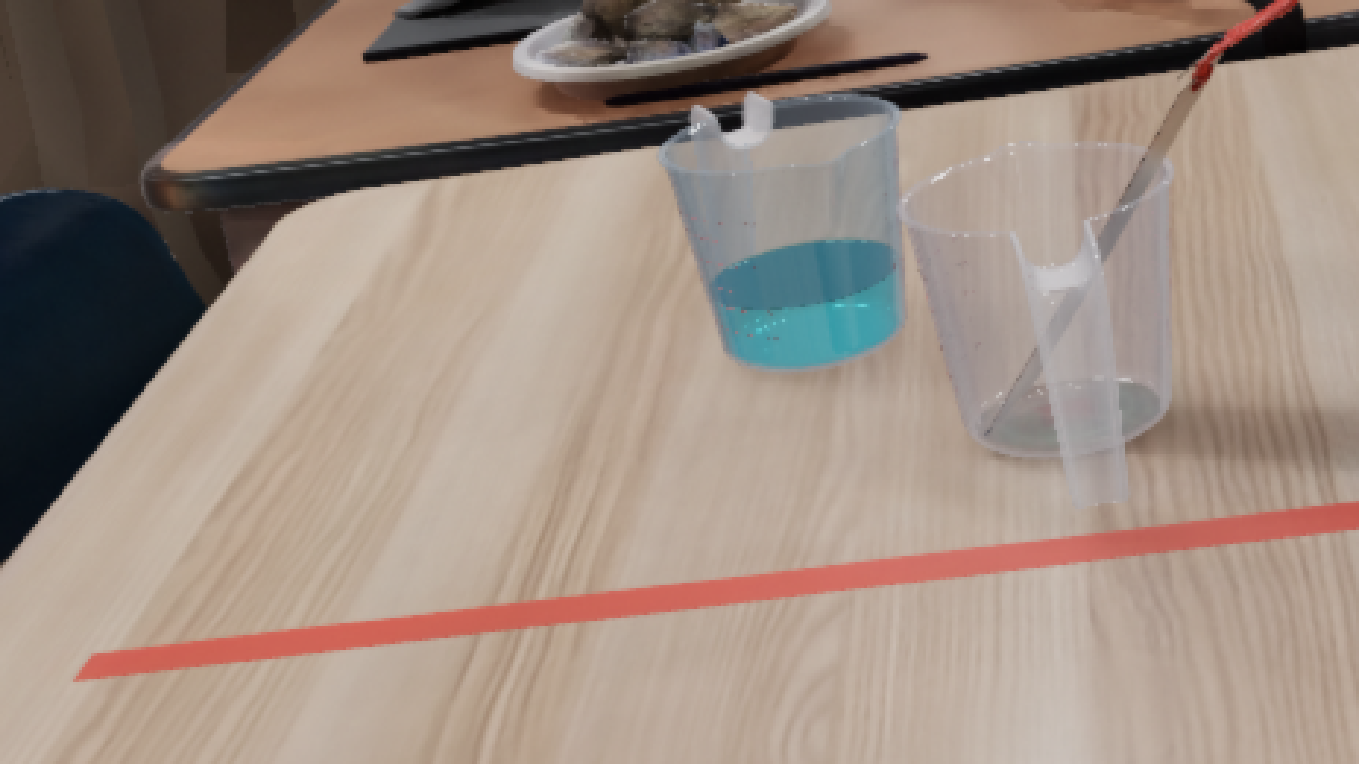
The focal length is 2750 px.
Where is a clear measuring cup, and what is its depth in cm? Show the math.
Pixel: (1047, 256)
Endpoints: (934, 323), (1171, 326)
Size in the image = sqrt((1171 - 934)^2 + (326 - 323)^2) = 237 px
Real size ≈ 8.0 cm
Distance from the camera = focal length * real size / size in the image = 2750 * 8.0 / 237 = 92.8 cm
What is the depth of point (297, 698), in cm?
86.5
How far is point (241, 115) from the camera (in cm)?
158.2
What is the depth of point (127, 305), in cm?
128.1
